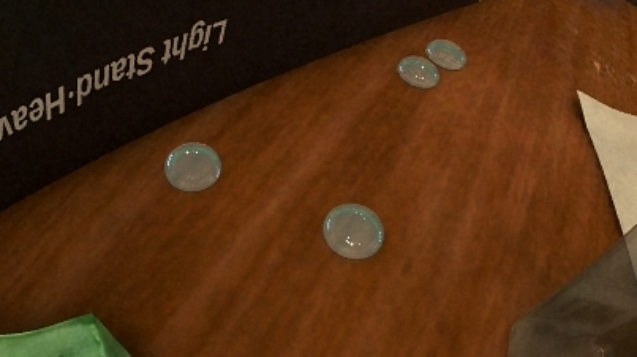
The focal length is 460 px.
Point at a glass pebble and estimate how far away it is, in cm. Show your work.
Location: (358, 221)
Opposite edges: (322, 232), (384, 232)
Apparent size = 384 - 322 = 62 px
True size: about 1.8 cm
Distance from the camera = focal length * true size / apparent size = 460 * 1.8 / 62 = 13.4 cm
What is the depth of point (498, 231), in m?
0.15
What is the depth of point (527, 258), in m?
0.15
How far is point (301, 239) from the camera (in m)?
0.13
